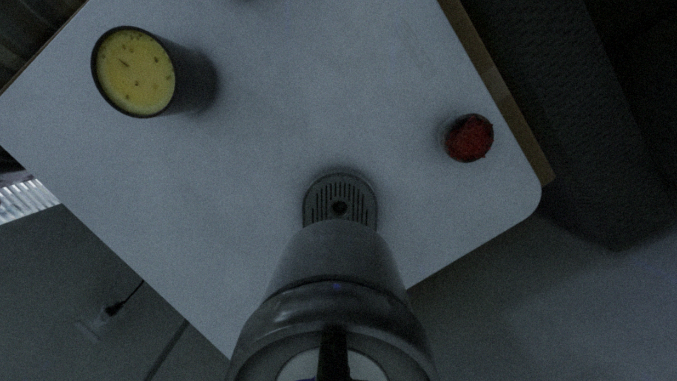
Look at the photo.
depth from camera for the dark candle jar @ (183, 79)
about 31cm
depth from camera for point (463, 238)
about 46cm
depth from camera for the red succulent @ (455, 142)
about 36cm
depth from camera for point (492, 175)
about 43cm
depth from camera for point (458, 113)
about 40cm
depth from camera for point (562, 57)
about 43cm
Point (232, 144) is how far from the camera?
about 42cm
